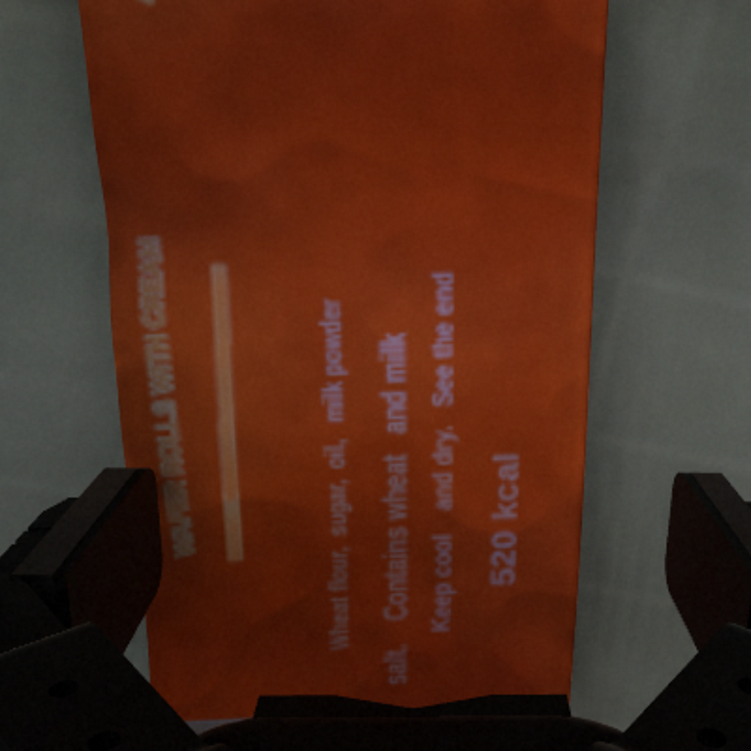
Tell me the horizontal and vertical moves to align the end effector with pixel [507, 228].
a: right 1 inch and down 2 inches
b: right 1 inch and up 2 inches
b

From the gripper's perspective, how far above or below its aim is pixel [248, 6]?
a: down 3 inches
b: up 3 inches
b

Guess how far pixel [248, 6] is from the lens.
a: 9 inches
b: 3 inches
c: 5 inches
c

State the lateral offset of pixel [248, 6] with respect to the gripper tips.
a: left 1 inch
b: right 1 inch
a

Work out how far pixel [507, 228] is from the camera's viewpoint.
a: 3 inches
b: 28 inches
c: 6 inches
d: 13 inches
c

